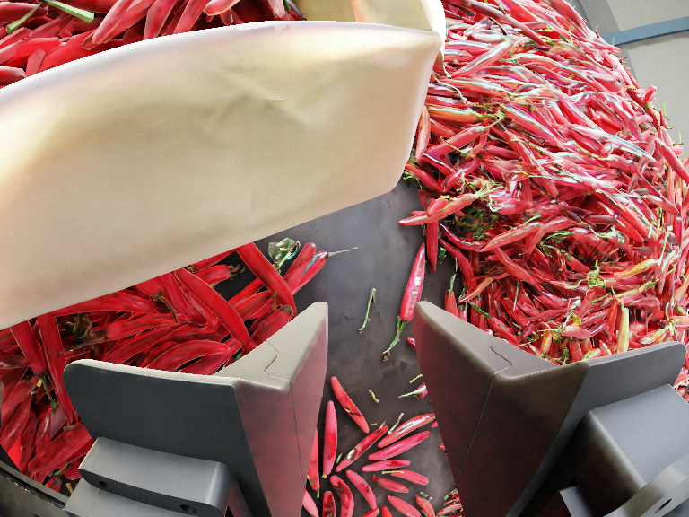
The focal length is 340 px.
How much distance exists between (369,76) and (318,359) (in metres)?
0.13

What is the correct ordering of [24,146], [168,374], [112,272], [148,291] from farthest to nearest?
[148,291] → [112,272] → [24,146] → [168,374]

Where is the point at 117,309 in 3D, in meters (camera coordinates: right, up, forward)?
(-0.173, -0.039, 0.215)

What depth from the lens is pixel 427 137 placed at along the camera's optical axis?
0.42 metres

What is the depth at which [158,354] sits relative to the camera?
0.24 m

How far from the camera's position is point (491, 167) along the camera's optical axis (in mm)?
438

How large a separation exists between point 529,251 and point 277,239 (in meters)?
0.35

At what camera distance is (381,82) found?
14.6cm

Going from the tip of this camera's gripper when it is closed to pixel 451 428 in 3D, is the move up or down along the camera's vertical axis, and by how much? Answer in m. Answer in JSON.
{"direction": "down", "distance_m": 0.023}

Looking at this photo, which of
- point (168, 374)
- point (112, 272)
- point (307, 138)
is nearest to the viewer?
point (168, 374)

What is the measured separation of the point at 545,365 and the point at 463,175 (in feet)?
1.39

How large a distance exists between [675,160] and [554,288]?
0.28 meters

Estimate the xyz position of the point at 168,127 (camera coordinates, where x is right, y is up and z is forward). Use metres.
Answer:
(-0.056, 0.042, 0.092)

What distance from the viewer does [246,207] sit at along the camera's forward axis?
4.93 inches

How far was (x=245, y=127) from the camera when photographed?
4.51 inches

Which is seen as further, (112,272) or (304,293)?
(304,293)

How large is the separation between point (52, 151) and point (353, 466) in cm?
48.7

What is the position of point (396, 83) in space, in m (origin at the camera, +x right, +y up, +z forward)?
(0.026, 0.087, 0.151)

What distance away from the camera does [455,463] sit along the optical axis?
7.0cm

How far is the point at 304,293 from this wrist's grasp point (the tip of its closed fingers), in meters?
0.27

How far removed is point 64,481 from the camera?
208mm

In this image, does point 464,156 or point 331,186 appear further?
point 464,156

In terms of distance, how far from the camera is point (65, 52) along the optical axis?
0.14m

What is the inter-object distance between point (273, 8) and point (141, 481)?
25.3 centimetres

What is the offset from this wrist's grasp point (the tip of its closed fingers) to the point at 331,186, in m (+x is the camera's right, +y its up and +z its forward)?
(-0.015, 0.052, 0.039)

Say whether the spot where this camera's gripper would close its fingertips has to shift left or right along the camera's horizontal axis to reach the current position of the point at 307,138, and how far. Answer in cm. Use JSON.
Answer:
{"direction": "left", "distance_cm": 2.4}

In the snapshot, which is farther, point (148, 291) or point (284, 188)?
point (148, 291)
